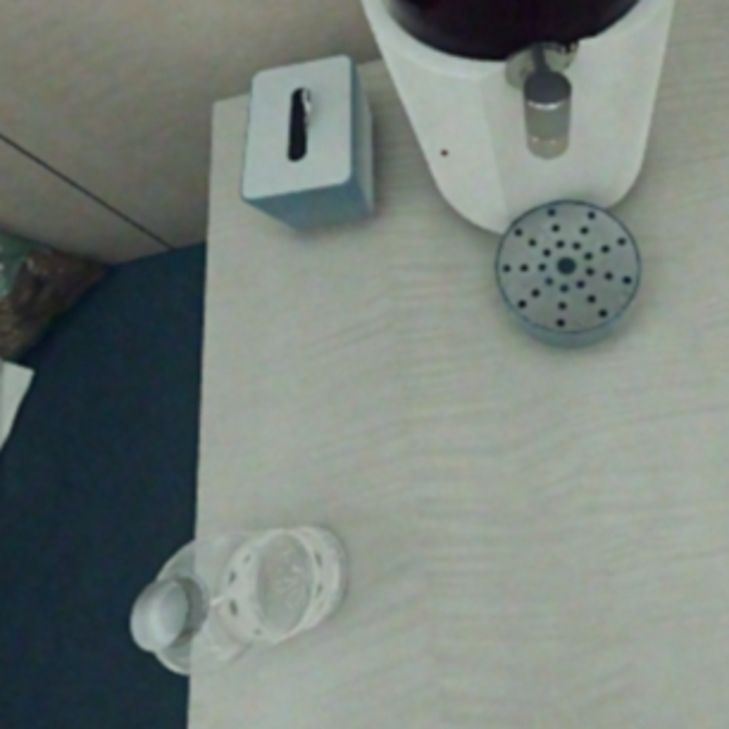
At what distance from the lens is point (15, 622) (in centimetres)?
95.7

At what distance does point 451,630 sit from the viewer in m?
0.470

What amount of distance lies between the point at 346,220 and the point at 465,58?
271 mm

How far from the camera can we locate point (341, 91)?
0.502 metres

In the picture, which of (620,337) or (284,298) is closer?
(620,337)

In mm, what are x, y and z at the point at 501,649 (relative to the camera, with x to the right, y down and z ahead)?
(104, 185, 456)

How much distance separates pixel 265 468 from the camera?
0.544m

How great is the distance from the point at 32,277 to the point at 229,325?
1.792 ft

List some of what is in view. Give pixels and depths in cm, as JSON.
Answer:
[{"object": "clear bottle", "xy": [263, 603], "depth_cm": 37.2}, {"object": "tissue box", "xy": [291, 208], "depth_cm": 52.3}]

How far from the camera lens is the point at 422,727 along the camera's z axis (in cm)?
46.6

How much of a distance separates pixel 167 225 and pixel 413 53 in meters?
0.721

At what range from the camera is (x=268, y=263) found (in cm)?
58.9

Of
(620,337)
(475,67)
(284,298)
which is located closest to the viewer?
(475,67)

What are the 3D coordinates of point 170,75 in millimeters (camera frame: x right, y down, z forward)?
(-213, -331, 626)

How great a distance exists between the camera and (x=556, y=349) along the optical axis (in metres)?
0.477

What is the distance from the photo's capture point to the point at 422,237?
1.769 ft

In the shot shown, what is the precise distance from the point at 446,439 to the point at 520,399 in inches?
2.70
